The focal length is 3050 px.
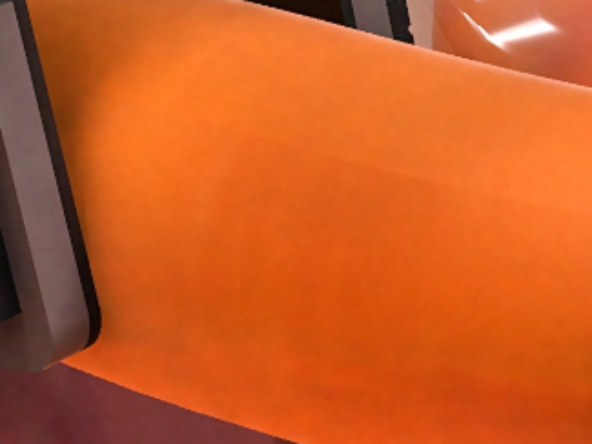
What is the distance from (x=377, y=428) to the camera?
0.29 meters

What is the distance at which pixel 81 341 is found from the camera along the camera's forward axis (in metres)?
0.31

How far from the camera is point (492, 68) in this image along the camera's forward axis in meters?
0.30

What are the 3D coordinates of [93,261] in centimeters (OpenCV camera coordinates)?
(-2.0, 0.4, 30.5)

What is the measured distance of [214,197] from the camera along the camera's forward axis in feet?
0.97

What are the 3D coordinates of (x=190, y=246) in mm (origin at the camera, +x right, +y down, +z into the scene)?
(-10, 2, 296)

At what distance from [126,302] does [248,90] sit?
25 millimetres

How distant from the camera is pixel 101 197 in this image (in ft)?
1.00

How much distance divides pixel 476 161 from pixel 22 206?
46mm

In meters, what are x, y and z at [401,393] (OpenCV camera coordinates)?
(0.010, 0.016, 0.284)

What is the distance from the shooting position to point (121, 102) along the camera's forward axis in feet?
1.00

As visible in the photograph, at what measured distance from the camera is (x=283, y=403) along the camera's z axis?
0.30 m

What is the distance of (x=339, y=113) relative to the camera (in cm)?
29.3

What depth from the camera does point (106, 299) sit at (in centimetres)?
30.5

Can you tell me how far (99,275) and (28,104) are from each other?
19 millimetres
